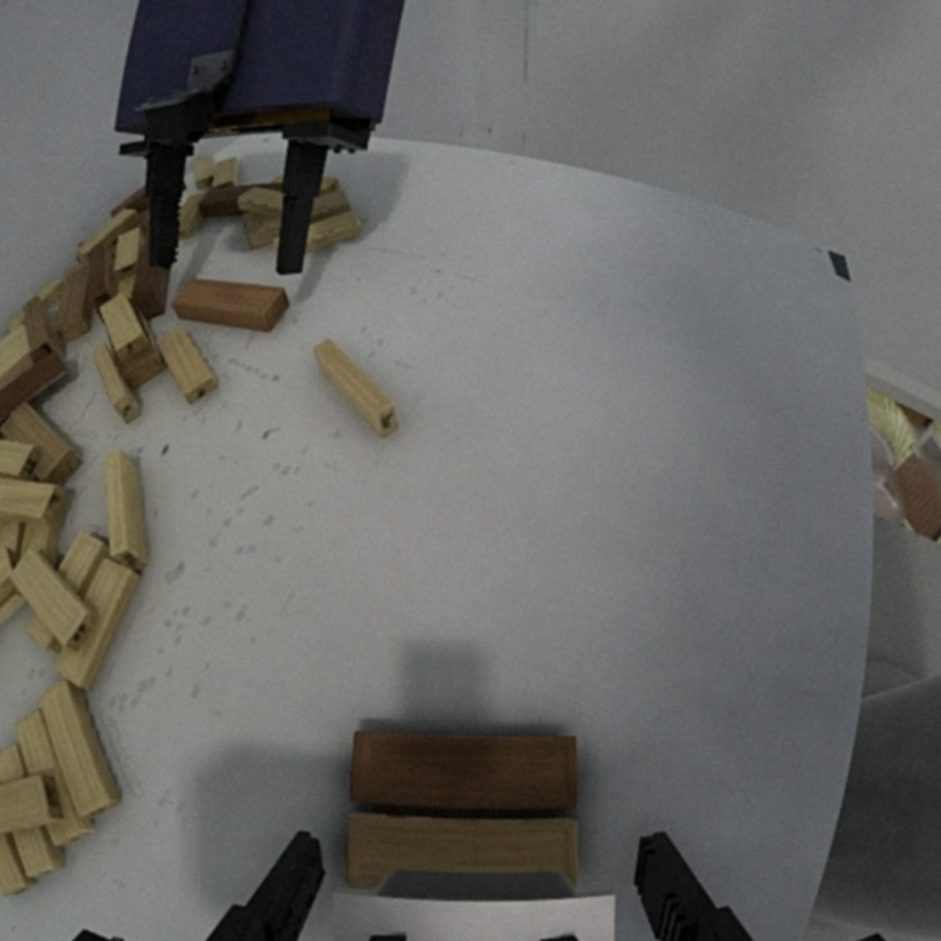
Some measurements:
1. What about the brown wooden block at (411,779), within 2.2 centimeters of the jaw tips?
no
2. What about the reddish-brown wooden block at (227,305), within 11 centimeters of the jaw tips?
no
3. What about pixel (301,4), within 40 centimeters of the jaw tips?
yes
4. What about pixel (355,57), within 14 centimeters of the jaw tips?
no
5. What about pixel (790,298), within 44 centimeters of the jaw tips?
yes
